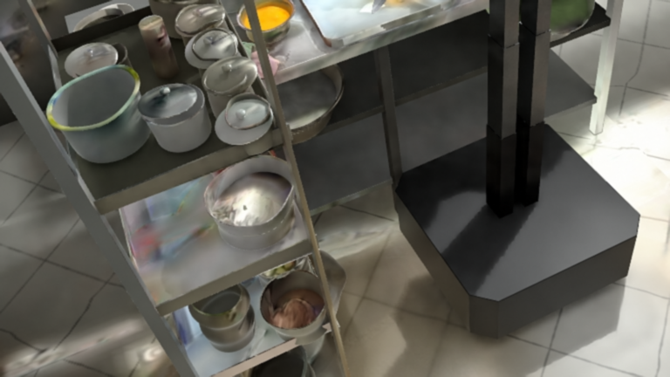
The camera is separated from the lidded container seen at (200, 47) by 1.51 meters.
The distance from the point at (468, 62) to the steel pot seen at (210, 201) is 1.12 meters.
Seen from the camera, the point at (111, 85) lies at a depth of 1.49 meters.
The point at (595, 200) sits 2.34 meters from the camera.
Going straight from the lidded container seen at (200, 47) to the point at (595, 200) covers 1.42 meters.
Seen from the camera, the steel pot seen at (210, 201) lies at a depth of 1.70 meters.
The distance between the lens and the point at (547, 158) is 2.49 meters.
Looking through the camera, the point at (227, 214) is about 1.70 meters away.
